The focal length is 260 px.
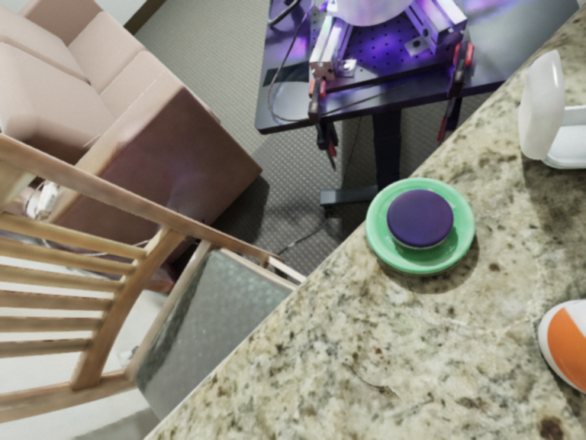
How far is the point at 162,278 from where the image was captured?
1227mm

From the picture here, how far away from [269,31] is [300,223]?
811mm

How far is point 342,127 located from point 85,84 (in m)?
1.338

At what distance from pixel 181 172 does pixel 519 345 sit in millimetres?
1086

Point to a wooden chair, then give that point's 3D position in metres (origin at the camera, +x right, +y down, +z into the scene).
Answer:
(226, 314), at (-0.150, 0.212, 0.584)

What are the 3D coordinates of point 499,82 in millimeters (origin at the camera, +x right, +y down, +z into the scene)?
(347, -231, 435)

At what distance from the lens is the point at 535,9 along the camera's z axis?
45.1 cm

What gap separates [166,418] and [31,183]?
1.284 m

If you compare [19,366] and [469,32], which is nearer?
[469,32]

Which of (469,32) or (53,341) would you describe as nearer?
(469,32)

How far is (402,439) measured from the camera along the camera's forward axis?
0.162 meters

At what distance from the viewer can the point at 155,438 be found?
0.713ft

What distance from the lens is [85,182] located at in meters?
0.434

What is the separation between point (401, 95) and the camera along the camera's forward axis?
0.490 metres

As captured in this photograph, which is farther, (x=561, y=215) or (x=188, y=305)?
(x=188, y=305)

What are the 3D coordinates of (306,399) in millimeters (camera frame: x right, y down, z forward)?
(10, 129, 187)

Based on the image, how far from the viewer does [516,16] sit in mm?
459

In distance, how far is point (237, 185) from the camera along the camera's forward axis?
4.229 feet
